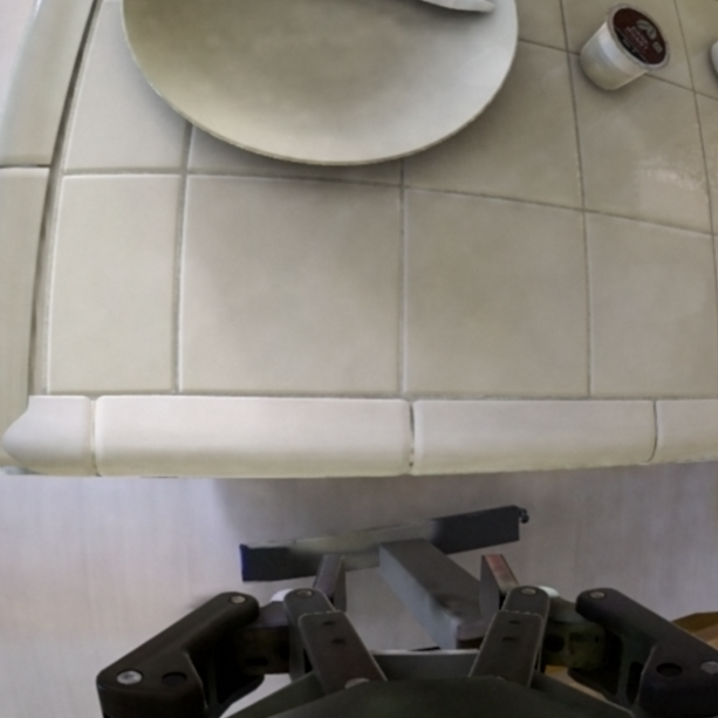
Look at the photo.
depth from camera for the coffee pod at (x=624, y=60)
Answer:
0.29 m
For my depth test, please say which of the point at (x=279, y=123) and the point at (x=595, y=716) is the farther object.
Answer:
The point at (x=279, y=123)
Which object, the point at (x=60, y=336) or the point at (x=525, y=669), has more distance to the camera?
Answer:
The point at (x=60, y=336)
